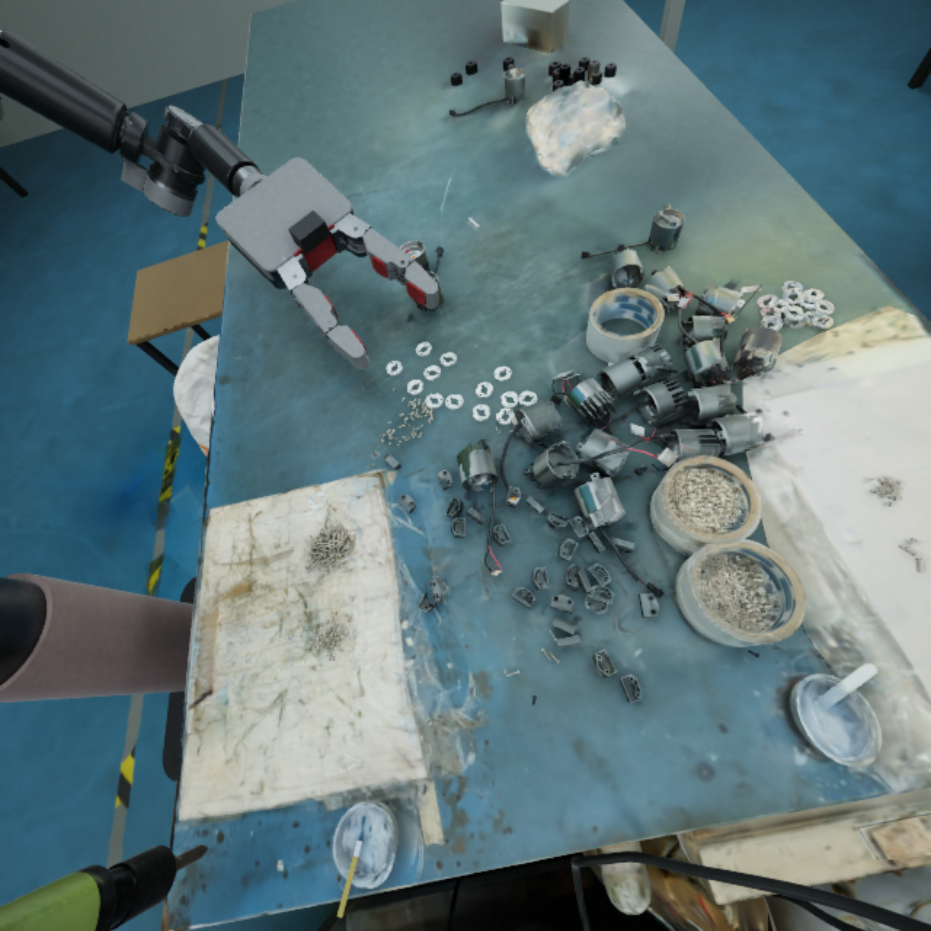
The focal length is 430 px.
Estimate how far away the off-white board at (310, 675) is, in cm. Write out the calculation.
Actual size ≈ 34.7 cm
Opposite edges: (277, 494), (333, 796)
Apparent size = sqrt((333 - 277)^2 + (796 - 494)^2) = 307 px
Depth = focal length * actual size / apparent size = 430 * 34.7 / 307 = 48.6 cm
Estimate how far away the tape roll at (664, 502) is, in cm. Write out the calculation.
Actual size ≈ 9.6 cm
Opposite edges: (691, 457), (715, 545)
Apparent size = sqrt((715 - 691)^2 + (545 - 457)^2) = 91 px
Depth = focal length * actual size / apparent size = 430 * 9.6 / 91 = 45.4 cm
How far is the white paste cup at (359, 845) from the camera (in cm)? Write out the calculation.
Actual size ≈ 6.1 cm
Opposite edges: (333, 845), (398, 845)
Apparent size = 398 - 333 = 65 px
Depth = focal length * actual size / apparent size = 430 * 6.1 / 65 = 40.4 cm
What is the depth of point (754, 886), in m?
0.308
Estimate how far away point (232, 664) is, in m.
0.490
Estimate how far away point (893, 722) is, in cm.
37.7
